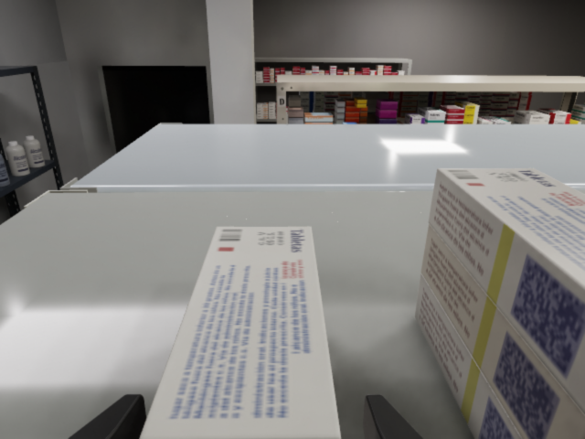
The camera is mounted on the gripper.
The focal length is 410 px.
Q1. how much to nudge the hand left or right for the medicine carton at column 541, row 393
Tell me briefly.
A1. About 2.9 inches to the right.

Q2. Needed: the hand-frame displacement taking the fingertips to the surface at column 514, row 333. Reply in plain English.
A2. To get to the surface at column 514, row 333: 2.9 inches to the right, 0.4 inches up and 0.8 inches forward.

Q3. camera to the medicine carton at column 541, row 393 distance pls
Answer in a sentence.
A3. The medicine carton at column 541, row 393 sits about 4.2 inches away.

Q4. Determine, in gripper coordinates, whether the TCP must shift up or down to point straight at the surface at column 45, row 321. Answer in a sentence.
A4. In the gripper's own frame, the vertical direction toward the surface at column 45, row 321 is down.

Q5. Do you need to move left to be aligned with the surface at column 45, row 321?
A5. Yes

